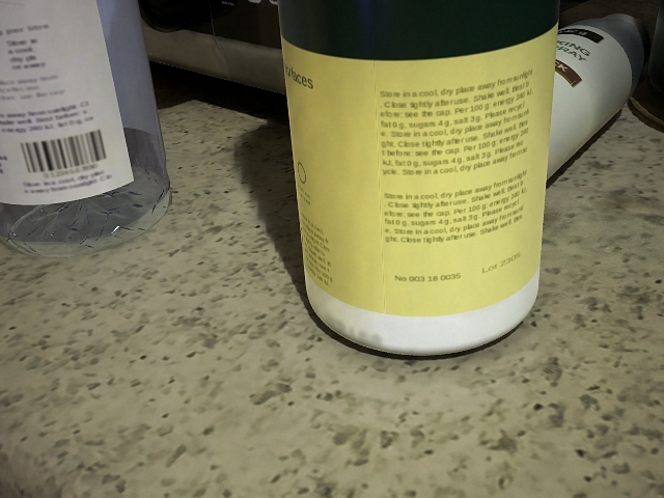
Input: the spot at (109, 172) vs the spot at (304, 429), which is further away
Output: the spot at (109, 172)
Input: Determine whether the spot at (220, 301) is located at a distance greater than 60 centimetres from the camera.
Output: nope
Input: How far from the spot at (91, 254) is the spot at (336, 141)? No need to be exact.
Output: approx. 15 centimetres
